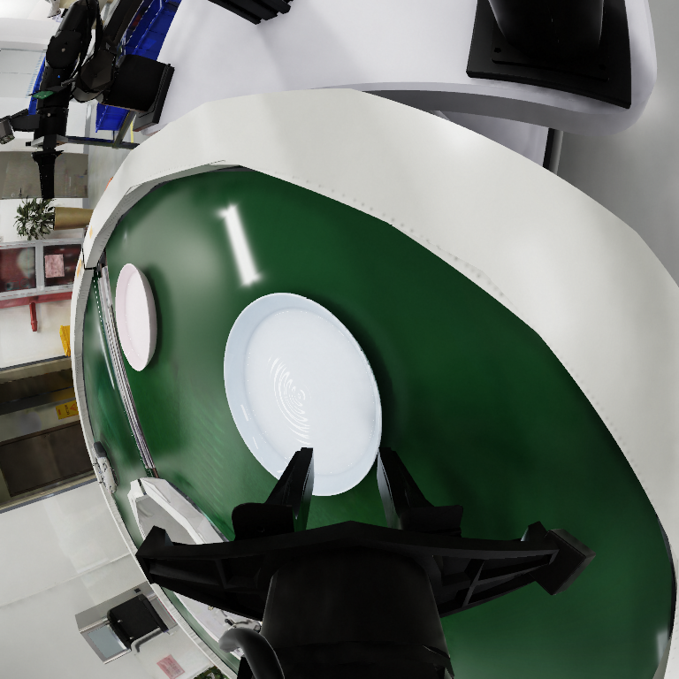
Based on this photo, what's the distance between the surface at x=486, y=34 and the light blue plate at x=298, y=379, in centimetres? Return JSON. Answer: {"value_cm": 31.4}
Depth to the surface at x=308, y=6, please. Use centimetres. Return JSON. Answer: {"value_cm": 22.4}
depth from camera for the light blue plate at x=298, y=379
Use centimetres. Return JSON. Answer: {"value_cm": 28.4}
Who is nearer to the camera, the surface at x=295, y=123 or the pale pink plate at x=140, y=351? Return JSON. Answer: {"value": "surface at x=295, y=123"}
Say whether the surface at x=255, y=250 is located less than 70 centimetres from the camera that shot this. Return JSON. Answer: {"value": true}
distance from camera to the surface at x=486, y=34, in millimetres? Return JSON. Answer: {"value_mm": 143}
